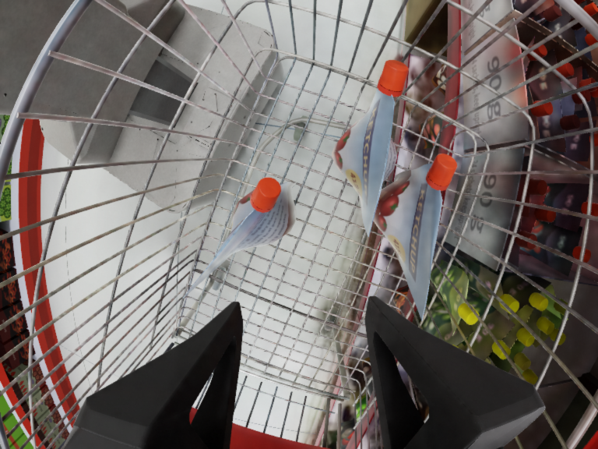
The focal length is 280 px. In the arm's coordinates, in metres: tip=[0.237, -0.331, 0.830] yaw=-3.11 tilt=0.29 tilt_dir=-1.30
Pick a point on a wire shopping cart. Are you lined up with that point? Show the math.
Wire shopping cart: at (244, 438)
Where the gripper would land: (316, 193)
Error right in the image ≈ -0.090 m
Error up in the image ≈ -0.291 m
Image right, in the arm's axes = (cos(yaw), sin(yaw)) = (cos(-3.11), sin(-3.11)) = (-1.000, -0.032)
Image up, in the arm's axes = (-sin(yaw), cos(yaw)) = (0.032, -1.000)
Move = error right × image right + error up × image up = -0.090 × (-1.000, -0.032) + (-0.291) × (0.032, -1.000) = (0.081, 0.294) m
New position = tip + move = (0.237, -0.331) + (0.081, 0.294) = (0.318, -0.037) m
Distance to move = √(0.081² + 0.294²) = 0.305 m
Lined up (within 0.02 m)? 0.305 ≥ 0.02, so no
